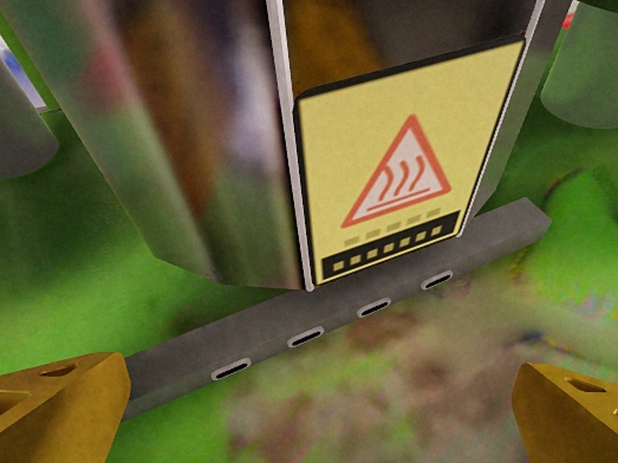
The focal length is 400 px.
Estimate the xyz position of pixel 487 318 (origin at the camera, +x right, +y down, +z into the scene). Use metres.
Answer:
(0.064, 0.031, 0.141)

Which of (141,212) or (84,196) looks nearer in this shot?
(141,212)

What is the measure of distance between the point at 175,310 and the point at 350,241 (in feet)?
0.291

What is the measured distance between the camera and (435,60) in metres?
0.065

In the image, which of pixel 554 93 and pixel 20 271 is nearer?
pixel 20 271

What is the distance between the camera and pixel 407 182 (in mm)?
85

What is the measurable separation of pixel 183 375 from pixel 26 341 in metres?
0.070

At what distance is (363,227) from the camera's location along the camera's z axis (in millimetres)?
91

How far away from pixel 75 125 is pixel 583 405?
109mm

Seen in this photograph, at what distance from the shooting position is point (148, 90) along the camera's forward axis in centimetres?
6.3

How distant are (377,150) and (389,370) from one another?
3.33 inches

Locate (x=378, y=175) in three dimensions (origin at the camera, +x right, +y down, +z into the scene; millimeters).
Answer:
(14, -11, 81)

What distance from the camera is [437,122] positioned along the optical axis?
0.076 meters

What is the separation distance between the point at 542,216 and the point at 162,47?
14.8 centimetres

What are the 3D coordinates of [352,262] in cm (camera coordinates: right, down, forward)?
(1.1, 0.8, 10.1)

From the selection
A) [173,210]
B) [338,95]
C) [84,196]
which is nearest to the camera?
[338,95]

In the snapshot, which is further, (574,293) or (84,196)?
(84,196)

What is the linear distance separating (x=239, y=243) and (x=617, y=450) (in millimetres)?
78

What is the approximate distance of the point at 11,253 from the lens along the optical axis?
0.579 feet

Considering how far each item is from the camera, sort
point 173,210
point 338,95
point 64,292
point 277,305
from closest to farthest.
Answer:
point 338,95, point 173,210, point 277,305, point 64,292

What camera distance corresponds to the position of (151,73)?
61 millimetres

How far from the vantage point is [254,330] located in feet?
0.428

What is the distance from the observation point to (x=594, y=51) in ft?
0.601
